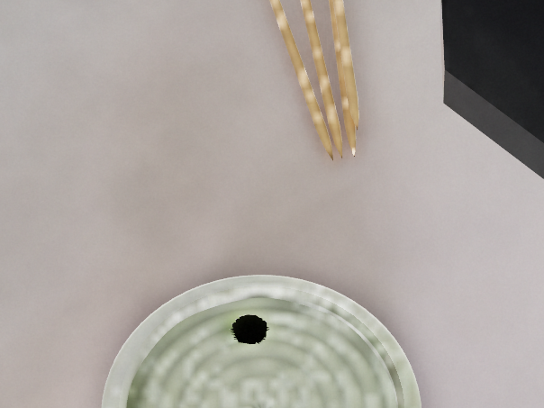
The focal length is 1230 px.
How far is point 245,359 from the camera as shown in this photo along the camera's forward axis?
201 mm

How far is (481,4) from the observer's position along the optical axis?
12.8 centimetres

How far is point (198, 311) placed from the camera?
0.206 m

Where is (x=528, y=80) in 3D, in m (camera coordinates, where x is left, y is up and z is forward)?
(-0.026, 0.012, 0.123)

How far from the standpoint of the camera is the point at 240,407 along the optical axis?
0.195m

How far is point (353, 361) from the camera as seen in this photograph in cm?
20.1

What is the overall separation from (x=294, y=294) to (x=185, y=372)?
23 millimetres

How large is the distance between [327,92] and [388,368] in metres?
0.079

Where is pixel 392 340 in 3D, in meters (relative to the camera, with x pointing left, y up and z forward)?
(-0.020, -0.022, 0.201)

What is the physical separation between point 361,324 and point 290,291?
0.013m

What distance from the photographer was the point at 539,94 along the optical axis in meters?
0.122

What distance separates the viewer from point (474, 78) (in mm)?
124

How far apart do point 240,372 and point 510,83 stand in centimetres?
9.0

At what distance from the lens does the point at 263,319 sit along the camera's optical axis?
0.676 ft

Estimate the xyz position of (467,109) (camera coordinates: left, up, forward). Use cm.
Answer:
(-2.0, 1.0, 12.6)

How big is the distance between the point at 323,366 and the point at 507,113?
8.8 cm

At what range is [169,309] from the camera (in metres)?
0.204

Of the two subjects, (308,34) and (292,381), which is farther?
(308,34)

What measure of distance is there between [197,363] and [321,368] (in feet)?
0.066
